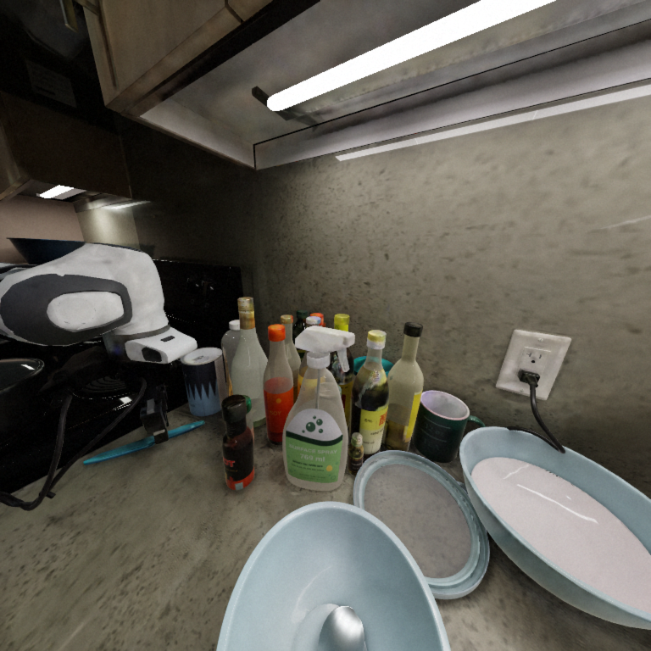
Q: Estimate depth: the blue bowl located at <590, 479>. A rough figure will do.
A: approximately 0.32m
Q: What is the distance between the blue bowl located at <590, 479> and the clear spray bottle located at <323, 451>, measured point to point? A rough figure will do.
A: approximately 0.39m
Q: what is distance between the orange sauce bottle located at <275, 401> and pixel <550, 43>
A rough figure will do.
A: approximately 0.64m
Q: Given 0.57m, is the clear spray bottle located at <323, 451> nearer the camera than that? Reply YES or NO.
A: YES
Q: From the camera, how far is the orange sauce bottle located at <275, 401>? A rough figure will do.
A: approximately 0.40m
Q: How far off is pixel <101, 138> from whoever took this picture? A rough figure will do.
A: approximately 0.84m
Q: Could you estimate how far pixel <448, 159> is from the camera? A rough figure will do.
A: approximately 0.37m
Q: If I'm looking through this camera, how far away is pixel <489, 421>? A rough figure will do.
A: approximately 0.43m
